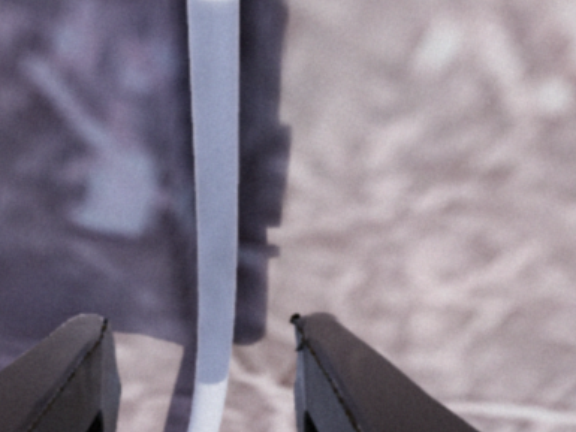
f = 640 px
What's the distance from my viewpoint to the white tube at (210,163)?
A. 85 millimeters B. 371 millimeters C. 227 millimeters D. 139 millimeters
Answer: A
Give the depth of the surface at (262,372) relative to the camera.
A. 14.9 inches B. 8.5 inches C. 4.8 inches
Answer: C
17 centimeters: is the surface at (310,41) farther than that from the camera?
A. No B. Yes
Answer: A
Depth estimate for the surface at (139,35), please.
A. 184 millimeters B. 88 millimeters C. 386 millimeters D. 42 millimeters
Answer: B
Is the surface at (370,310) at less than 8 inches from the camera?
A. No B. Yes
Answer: B
